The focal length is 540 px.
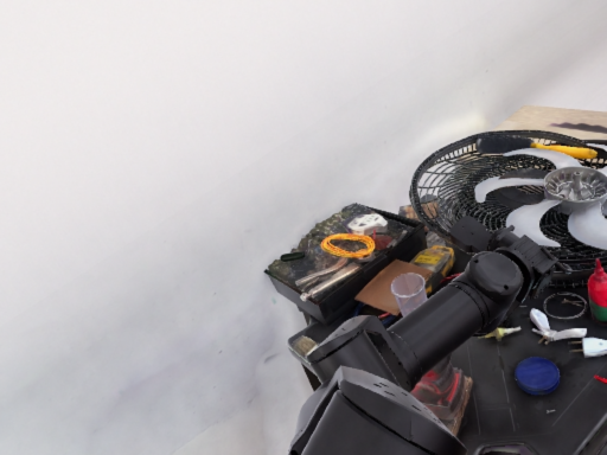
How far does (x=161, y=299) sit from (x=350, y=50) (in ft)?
2.340

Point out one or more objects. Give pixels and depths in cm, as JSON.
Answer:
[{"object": "black fan grille", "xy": [511, 198], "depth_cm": 114.3}, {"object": "fan blades", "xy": [585, 215], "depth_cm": 105.8}]

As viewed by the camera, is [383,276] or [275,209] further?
[275,209]

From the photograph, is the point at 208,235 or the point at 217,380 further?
the point at 217,380

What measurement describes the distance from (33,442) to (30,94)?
0.688 metres

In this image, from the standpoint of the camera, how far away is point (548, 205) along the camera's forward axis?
42.47 inches

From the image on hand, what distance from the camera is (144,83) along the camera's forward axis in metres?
1.027

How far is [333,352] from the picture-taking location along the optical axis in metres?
0.608

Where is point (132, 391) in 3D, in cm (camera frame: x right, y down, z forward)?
(-37.6, 36.0, 119.1)

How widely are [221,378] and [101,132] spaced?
2.138 feet

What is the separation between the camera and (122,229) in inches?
42.56

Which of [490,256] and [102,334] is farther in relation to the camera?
[102,334]

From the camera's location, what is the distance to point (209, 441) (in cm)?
135.1

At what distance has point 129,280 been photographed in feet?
3.670

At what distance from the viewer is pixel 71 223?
102.2 cm

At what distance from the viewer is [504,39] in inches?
61.60

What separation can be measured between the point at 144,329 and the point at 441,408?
641 mm

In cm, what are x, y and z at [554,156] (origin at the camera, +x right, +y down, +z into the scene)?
(56.4, -15.9, 122.1)
